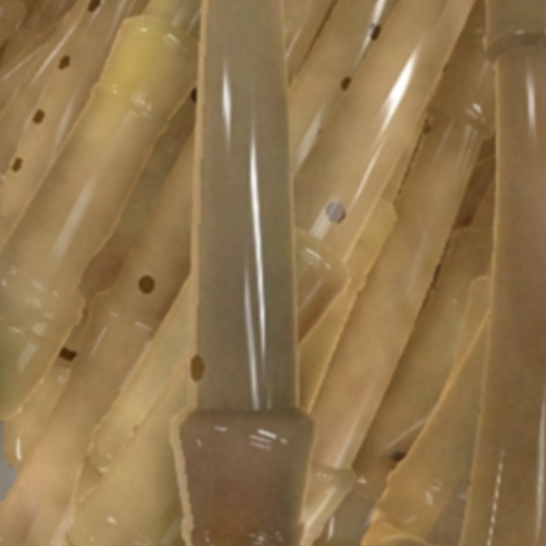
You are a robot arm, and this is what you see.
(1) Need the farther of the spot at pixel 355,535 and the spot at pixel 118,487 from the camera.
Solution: the spot at pixel 355,535
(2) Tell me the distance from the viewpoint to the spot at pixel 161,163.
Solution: 194 millimeters
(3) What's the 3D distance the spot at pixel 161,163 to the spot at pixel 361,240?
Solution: 69 millimeters
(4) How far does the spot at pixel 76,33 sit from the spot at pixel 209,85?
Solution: 85 millimeters
